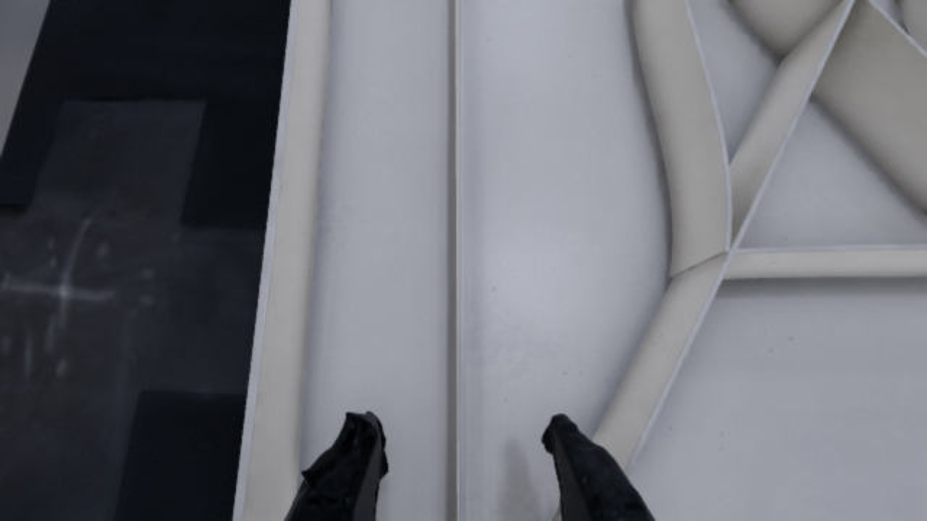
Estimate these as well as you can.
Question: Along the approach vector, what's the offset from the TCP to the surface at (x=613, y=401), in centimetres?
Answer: Approx. 3.6 centimetres.

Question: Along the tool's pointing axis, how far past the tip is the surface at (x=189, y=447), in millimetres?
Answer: Approx. 29 millimetres.

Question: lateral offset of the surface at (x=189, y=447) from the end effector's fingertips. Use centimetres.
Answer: Left: 9.4 centimetres.

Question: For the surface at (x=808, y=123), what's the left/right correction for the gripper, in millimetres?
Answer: Right: 134 millimetres.

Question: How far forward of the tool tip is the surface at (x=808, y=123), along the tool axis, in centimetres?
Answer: Approx. 11.1 centimetres.

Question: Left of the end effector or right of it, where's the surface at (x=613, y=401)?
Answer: Right.

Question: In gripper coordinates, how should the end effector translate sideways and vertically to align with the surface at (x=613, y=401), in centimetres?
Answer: Right: 4.8 centimetres, then down: 3.3 centimetres.

